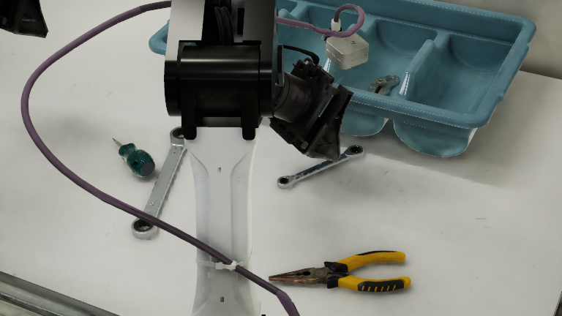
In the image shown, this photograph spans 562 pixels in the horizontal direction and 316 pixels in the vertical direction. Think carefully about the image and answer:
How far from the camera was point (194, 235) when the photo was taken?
1.19 meters

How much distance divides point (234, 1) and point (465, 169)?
548mm

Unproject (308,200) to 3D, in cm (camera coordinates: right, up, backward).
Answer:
(3.6, -5.7, -123.3)

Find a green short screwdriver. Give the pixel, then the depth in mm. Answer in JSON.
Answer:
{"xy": [129, 155], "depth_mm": 1275}

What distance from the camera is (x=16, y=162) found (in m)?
1.32

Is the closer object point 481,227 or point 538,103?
point 481,227

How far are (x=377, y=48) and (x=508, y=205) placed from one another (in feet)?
1.31

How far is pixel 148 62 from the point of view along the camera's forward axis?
1521mm

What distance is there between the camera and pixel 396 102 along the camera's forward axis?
123.9cm

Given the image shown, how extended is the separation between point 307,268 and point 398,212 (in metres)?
0.16

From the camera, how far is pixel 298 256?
3.772ft

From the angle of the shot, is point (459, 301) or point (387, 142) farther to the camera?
point (387, 142)

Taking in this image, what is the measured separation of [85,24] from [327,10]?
1.407 ft

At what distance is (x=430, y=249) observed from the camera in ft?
3.78

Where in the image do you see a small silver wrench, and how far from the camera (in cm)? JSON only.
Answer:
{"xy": [286, 184], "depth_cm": 124.8}

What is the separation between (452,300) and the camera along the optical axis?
1.08m

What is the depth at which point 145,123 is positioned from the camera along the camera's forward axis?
1384 millimetres

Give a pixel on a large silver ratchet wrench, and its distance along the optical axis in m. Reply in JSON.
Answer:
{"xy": [163, 174], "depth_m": 1.271}

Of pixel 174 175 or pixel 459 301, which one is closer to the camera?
pixel 459 301

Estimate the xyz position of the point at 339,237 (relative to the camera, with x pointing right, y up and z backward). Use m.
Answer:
(0.074, -0.100, -1.175)
